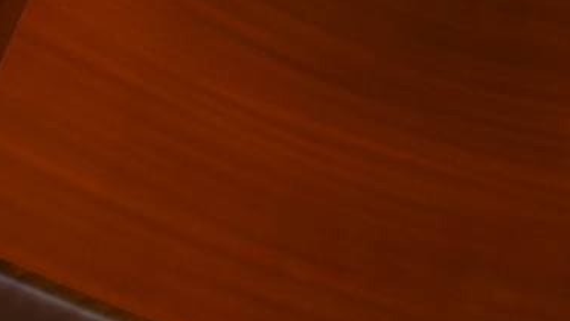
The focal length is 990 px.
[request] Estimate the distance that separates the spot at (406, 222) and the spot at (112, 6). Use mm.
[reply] around 51 mm
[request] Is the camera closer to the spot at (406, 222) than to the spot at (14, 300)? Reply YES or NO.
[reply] NO
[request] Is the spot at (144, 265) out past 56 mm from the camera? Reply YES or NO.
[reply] YES
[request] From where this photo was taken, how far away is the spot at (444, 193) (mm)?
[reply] around 144 mm
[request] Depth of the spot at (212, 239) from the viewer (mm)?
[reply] around 127 mm
